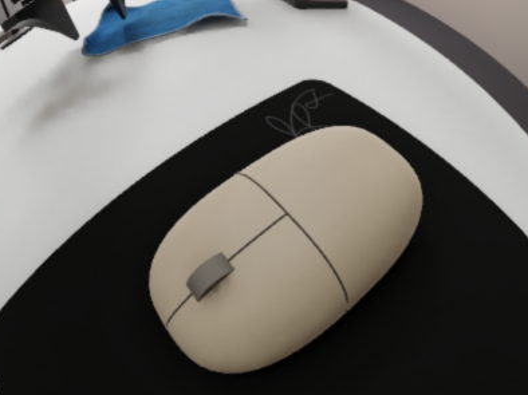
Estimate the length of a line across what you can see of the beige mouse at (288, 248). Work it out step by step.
True span ≈ 5.2 cm
Endpoints: (233, 177), (341, 317)
Span in the image = √((341 - 233)² + (317 - 177)²) = 177 px
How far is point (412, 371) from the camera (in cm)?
7.9
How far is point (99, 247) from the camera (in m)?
0.096
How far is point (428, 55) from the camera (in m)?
0.202
